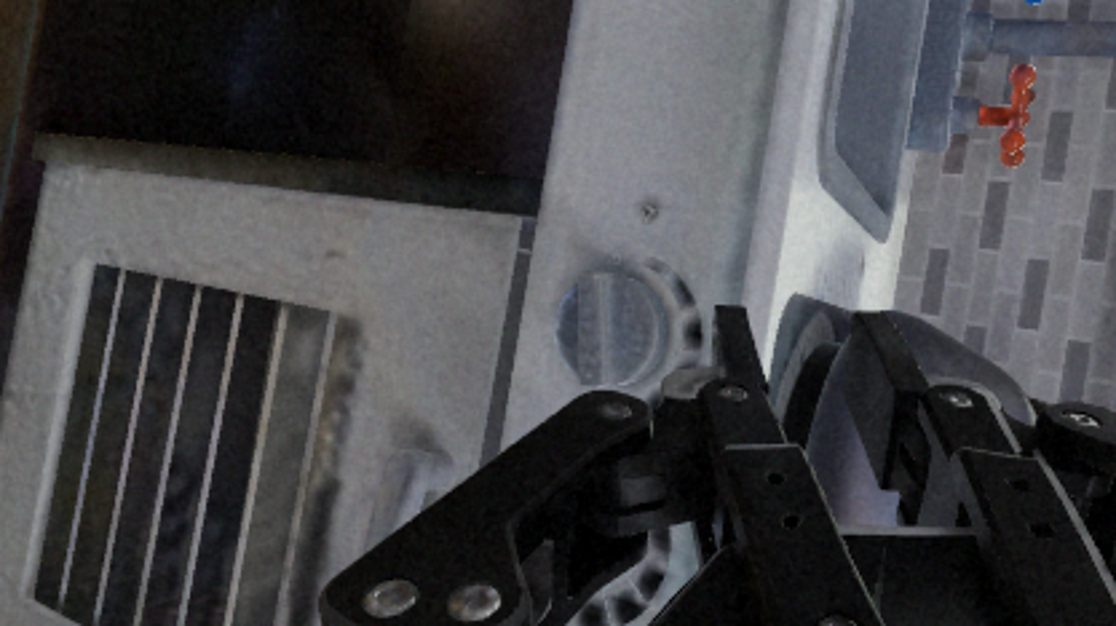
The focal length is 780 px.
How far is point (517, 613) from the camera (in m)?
0.081
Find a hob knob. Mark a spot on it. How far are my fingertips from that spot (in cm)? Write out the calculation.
Where the fingertips would meet: at (793, 348), depth ≈ 17.4 cm
Hob knob: at (630, 338), depth ≈ 26.6 cm
Forward = object depth - fingertip depth = 26.6 - 17.4 = 9.2 cm
Right of the fingertips ≈ -3.8 cm
Down from the fingertips ≈ 0.2 cm
Straight-line distance = sqrt(forward^2 + right^2 + down^2) = sqrt(9.2^2 + (-3.8)^2 + 0.2^2) = 10.0 cm
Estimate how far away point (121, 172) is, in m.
0.414
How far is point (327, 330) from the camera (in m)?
0.355
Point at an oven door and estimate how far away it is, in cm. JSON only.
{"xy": [223, 440], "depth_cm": 37.6}
